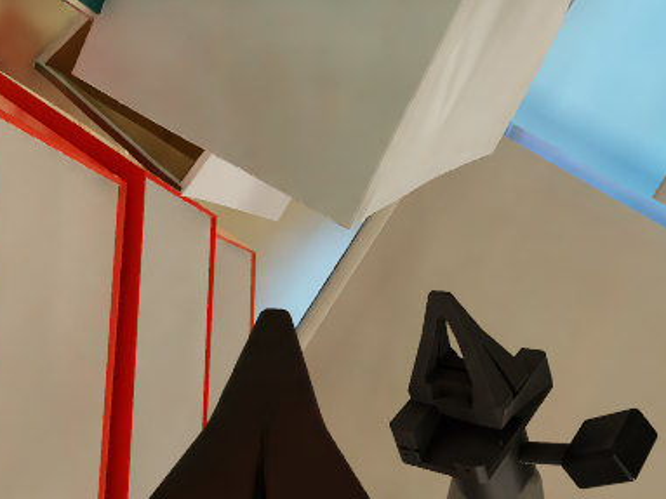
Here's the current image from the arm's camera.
Give me the fingertip distance to the point at x=117, y=206. Answer: About 25.4 centimetres.
fingertips—the point at x=200, y=345 distance? Answer: About 35.6 centimetres.
